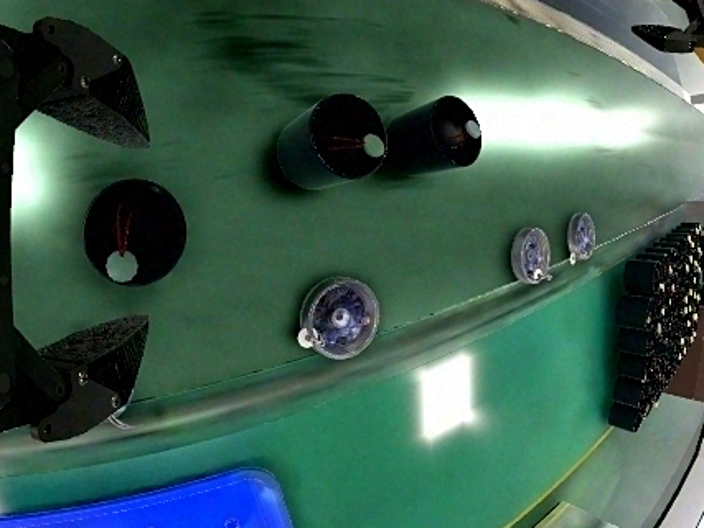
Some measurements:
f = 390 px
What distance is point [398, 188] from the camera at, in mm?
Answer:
About 369 mm from the camera.
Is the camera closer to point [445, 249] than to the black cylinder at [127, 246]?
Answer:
no
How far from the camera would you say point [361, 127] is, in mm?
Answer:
Around 290 mm.
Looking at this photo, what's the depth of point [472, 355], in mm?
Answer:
About 431 mm.
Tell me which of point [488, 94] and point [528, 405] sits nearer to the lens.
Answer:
Point [488, 94] is nearer.
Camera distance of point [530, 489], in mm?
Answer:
I'd say 549 mm.
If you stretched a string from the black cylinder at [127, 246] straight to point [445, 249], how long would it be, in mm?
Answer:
Approximately 304 mm.
